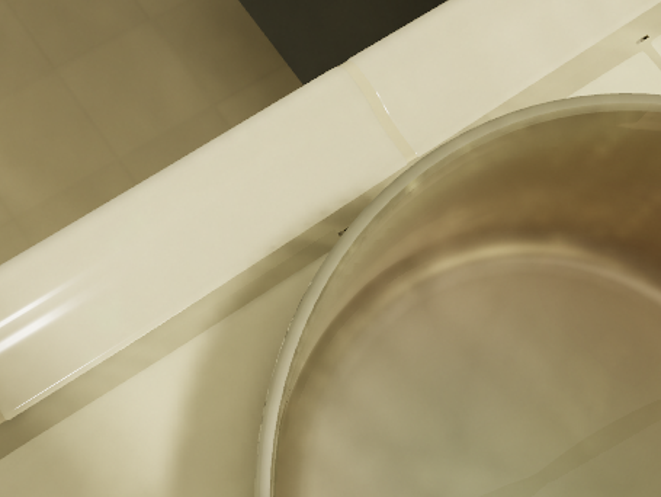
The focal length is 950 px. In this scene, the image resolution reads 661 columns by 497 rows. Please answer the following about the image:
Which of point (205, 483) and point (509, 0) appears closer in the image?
point (205, 483)

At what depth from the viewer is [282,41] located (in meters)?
1.334

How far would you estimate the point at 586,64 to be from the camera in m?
0.281

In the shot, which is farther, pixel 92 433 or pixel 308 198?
pixel 308 198

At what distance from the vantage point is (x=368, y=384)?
23.0 cm

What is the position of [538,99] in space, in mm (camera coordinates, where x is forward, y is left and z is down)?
(273, -58, -41)

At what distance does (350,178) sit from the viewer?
25.2cm

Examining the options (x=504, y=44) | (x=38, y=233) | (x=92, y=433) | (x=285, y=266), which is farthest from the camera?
(x=38, y=233)

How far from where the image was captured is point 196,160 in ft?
0.790

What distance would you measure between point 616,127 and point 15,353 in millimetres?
142

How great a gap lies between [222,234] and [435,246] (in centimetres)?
5.3

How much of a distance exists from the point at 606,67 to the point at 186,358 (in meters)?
0.148

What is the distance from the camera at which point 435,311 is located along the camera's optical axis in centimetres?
24.0

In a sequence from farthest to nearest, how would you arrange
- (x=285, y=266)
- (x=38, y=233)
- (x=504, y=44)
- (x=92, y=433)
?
(x=38, y=233) > (x=504, y=44) > (x=285, y=266) > (x=92, y=433)

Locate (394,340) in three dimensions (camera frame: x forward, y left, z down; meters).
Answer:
(0.235, -0.016, 0.023)

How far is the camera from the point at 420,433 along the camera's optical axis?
22.9 cm

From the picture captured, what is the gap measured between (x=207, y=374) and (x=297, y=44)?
1.155m

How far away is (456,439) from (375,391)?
0.023m

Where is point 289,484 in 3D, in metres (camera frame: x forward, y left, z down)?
(0.217, 0.009, 0.055)

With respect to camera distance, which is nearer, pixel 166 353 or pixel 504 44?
pixel 166 353

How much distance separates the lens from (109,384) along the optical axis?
0.721 ft

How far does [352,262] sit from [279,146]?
0.076 m

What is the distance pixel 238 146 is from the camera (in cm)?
24.5
